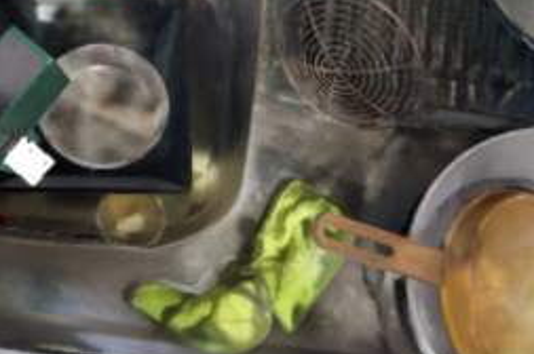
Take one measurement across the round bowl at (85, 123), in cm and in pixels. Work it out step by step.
Physical size ≈ 12.0 cm
Opposite edges: (89, 166), (125, 48)
Size in pixels = √((125 - 89)² + (166 - 48)²) = 123 px
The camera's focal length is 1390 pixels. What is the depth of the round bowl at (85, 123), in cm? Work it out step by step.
Depth = focal length · physical size / size in pixels = 1390 · 12.0 / 123 = 135.6 cm
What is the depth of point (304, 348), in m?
1.175
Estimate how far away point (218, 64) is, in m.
1.381
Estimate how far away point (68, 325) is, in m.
1.162
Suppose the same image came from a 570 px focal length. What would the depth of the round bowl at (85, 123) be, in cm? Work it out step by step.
Depth = focal length · physical size / size in pixels = 570 · 12.0 / 123 = 55.6 cm
